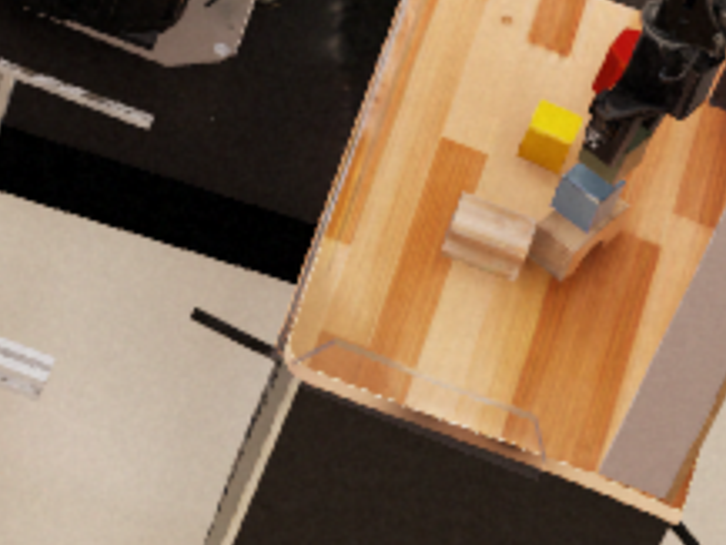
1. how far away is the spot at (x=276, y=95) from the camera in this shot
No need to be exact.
391 cm
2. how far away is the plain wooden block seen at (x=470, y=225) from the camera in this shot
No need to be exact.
333 cm
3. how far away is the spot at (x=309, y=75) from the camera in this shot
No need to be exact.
389 cm
